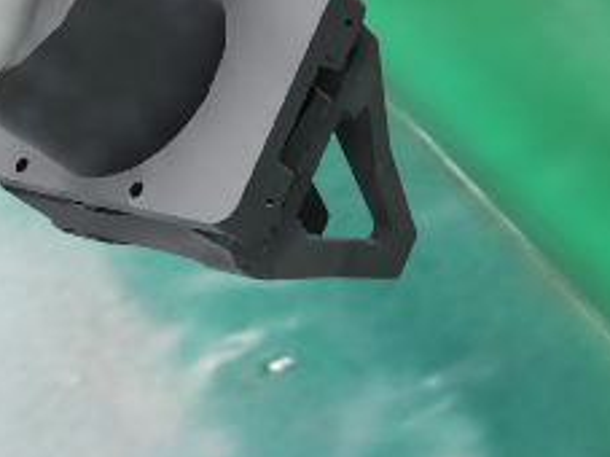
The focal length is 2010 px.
### How far is the point at (210, 189) to the point at (380, 165)? [mm] Reply in plain English.
Roughly 79 mm in a straight line.

### What's the depth of the point at (294, 17) in this frame? [mm] Reply in plain English.
The point at (294, 17) sits about 449 mm away.

### Compute the depth of the point at (36, 47) in camera coordinates. [mm] Reply in plain English.
It's roughly 422 mm from the lens.

### Need to know the nearer one: the point at (14, 100) or the point at (380, 165). Reply in plain English.
That's the point at (14, 100).

